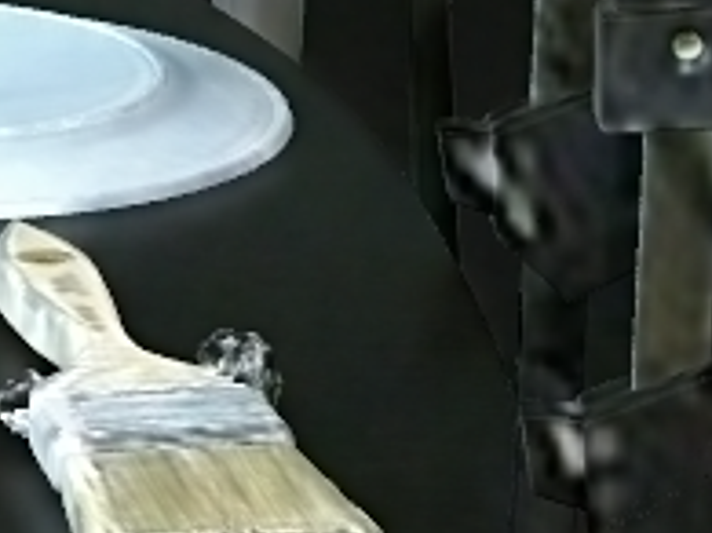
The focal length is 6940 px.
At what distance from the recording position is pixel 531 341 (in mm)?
1694

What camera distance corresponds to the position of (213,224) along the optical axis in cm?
167.6

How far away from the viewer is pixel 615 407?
147.2 centimetres

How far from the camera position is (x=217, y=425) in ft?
4.854

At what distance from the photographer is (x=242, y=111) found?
1751mm

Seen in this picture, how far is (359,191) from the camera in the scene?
1708mm

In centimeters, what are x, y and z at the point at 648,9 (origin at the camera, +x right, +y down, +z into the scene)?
(6.1, -5.4, 145.4)

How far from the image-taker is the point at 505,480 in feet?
4.917

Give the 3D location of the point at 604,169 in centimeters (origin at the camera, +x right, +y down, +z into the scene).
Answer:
(6.0, -2.3, 167.4)

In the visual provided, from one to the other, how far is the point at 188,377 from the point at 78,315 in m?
0.048

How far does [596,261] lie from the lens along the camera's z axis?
1681 millimetres
